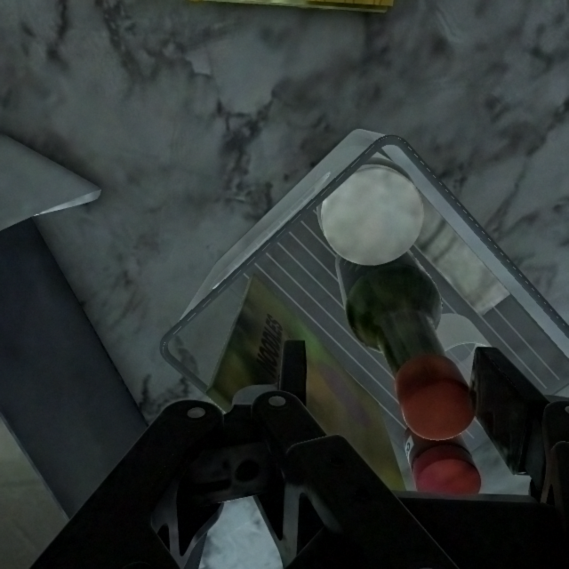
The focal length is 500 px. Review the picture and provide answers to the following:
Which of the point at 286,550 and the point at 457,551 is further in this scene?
the point at 286,550

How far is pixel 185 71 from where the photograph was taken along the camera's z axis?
0.31 metres

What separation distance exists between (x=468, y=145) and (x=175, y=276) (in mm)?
216

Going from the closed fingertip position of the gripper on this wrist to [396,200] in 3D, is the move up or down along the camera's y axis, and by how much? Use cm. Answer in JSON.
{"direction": "up", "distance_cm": 6.6}

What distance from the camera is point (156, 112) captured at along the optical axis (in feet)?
1.04

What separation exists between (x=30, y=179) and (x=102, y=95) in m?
0.07

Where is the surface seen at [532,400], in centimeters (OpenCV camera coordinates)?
(6.2, 2.9, 12.5)

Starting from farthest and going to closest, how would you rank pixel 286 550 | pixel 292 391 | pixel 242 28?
1. pixel 242 28
2. pixel 292 391
3. pixel 286 550

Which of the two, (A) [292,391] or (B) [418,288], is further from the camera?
(B) [418,288]

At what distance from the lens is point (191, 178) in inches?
13.02

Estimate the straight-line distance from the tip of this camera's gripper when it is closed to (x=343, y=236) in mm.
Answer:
84

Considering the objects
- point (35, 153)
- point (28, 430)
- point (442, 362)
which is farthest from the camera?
point (35, 153)

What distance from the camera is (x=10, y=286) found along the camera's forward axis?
298 mm

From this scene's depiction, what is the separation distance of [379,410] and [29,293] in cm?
25.1

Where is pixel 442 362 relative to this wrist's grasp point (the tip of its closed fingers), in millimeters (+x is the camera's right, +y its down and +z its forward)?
(23, 1, 10)

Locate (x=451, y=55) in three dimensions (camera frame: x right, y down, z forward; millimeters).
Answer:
(101, -138, 299)

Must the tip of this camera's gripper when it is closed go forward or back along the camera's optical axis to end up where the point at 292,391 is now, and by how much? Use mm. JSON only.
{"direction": "back", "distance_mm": 41}

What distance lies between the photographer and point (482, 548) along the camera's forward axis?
7.9 cm

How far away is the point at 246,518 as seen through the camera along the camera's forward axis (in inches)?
16.82

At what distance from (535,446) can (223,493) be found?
0.254 feet

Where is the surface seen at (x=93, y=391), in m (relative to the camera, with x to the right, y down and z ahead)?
(-0.134, 0.075, 0.349)

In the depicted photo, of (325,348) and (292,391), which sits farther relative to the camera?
(325,348)

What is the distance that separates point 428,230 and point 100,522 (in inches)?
10.74

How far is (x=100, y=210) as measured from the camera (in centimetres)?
34.1

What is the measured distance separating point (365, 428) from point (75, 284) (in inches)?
8.98

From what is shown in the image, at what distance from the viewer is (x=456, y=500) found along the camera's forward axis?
0.297 ft

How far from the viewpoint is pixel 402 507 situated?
0.08m
